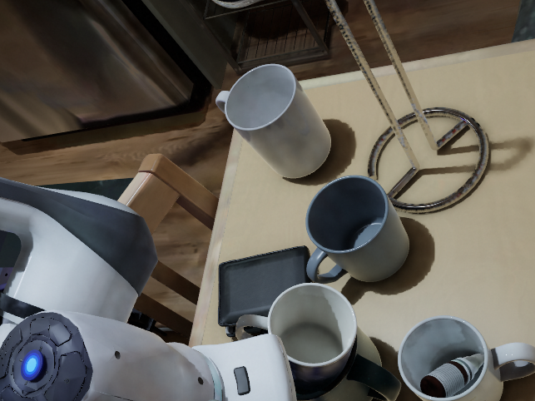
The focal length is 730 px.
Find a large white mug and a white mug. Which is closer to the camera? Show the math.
Large white mug: pixel (266, 107), depth ≈ 87.7 cm
White mug: pixel (414, 358), depth ≈ 66.5 cm
Depths: 66.5 < 87.7
Closer to the camera: white mug
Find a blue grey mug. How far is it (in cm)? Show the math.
Pixel: (360, 205)
Edges: (353, 174), (358, 280)
Apparent span = √((358 − 353)² + (280 − 174)²) = 106 px
Physical span ≈ 11.3 cm
Distance from the camera = focal length × physical span ÷ apparent span = 730 × 11.3 ÷ 106 = 77.8 cm
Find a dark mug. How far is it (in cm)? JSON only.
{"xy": [360, 388], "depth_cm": 68.9}
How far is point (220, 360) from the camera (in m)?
0.54
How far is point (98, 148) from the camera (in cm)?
233.2
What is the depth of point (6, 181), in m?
0.51
